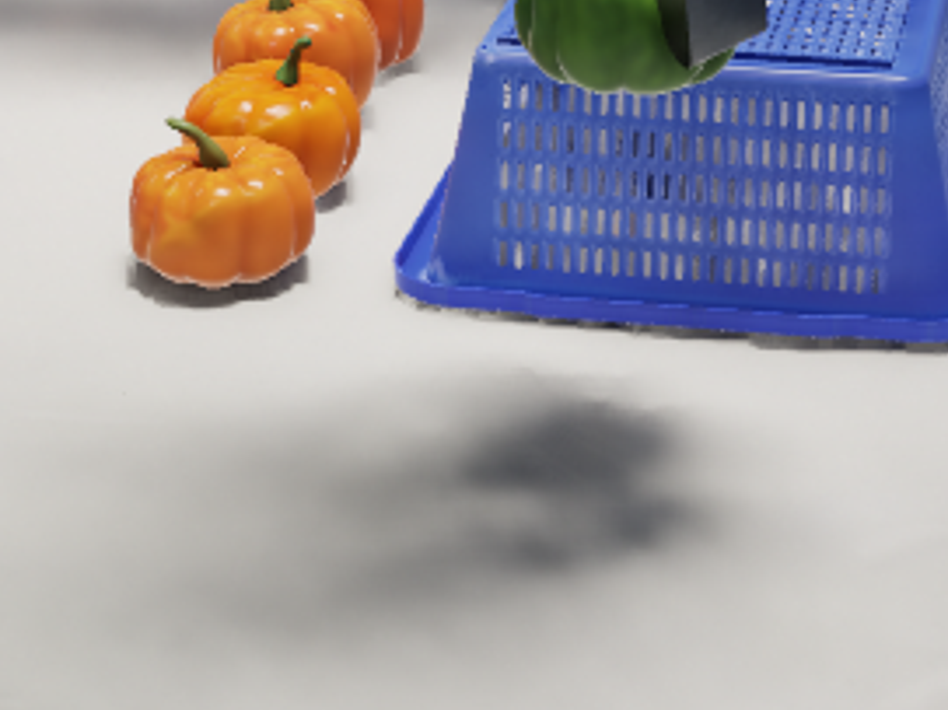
> Could you tell me the width of the orange pumpkin located at [190, 208]?
0.08 m
> depth of the orange pumpkin located at [190, 208]
1.32 m
> how far away is the blue plastic basket from the camera in this shot
1.31 m
